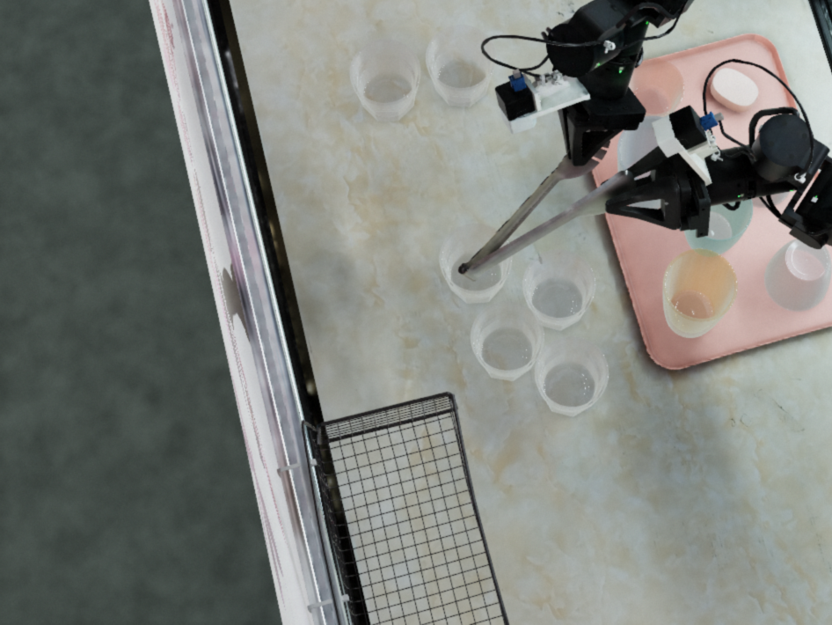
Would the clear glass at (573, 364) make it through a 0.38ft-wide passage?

yes

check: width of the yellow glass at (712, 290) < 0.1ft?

no

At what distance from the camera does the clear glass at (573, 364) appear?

around 8ft

